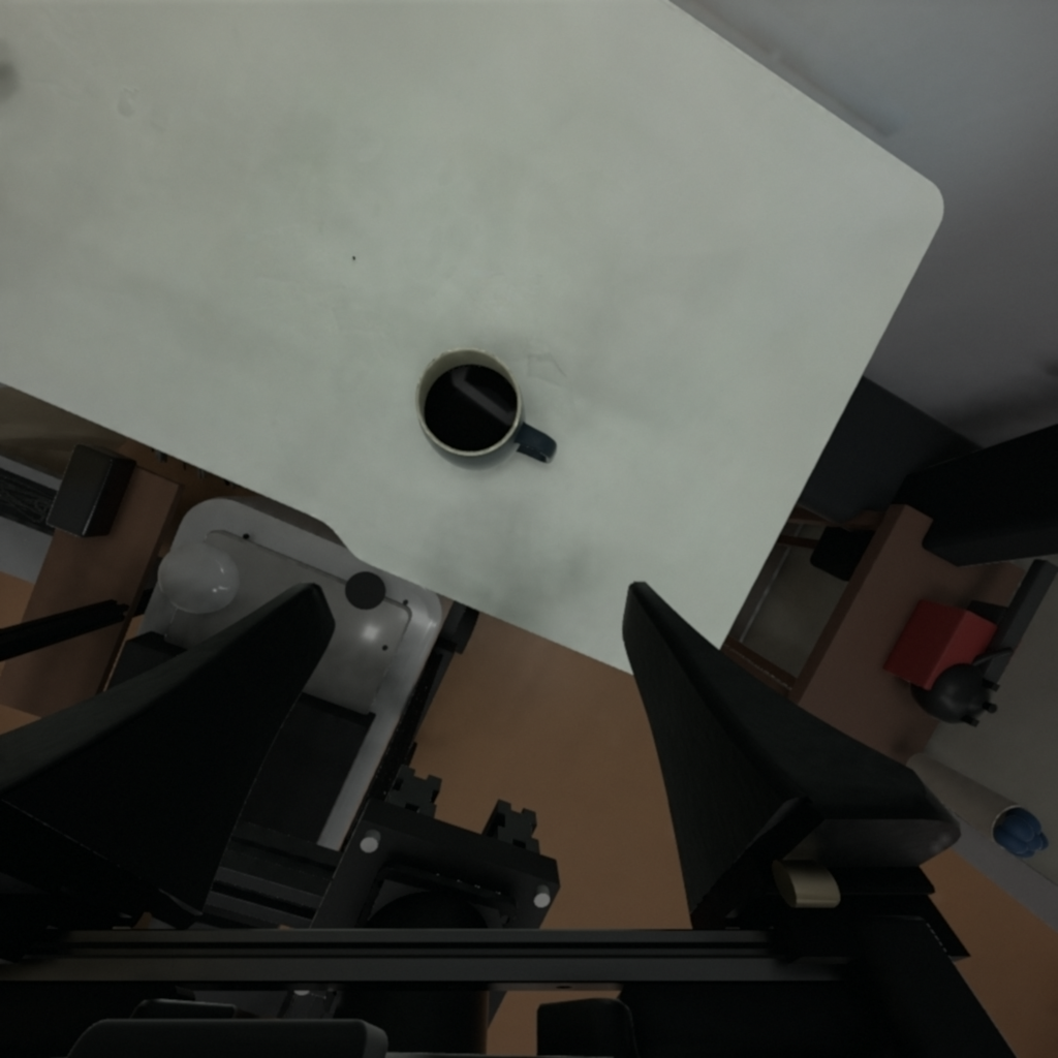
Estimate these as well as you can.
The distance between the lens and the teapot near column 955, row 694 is 51.7cm.
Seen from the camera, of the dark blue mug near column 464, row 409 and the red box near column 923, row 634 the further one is the red box.
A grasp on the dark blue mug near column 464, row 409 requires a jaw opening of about 8.0cm.
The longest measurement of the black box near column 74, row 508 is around 14.1cm.
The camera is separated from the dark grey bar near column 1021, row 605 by 51.8cm.
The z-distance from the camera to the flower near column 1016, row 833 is 45.3cm.
